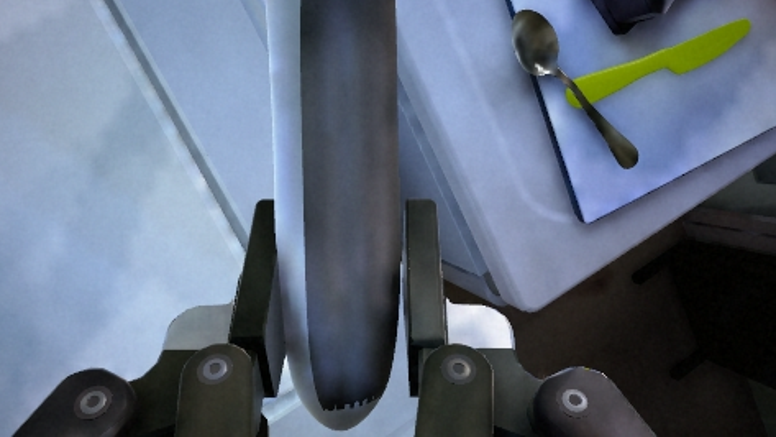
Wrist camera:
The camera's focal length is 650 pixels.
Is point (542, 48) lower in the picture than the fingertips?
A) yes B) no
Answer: B
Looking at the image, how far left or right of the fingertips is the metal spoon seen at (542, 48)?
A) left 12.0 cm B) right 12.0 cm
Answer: B
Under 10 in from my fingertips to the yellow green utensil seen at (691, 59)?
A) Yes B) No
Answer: B
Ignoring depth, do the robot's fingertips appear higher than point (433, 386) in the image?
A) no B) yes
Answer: B
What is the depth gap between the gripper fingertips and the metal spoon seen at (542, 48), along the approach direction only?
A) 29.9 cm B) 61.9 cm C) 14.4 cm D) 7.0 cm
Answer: A
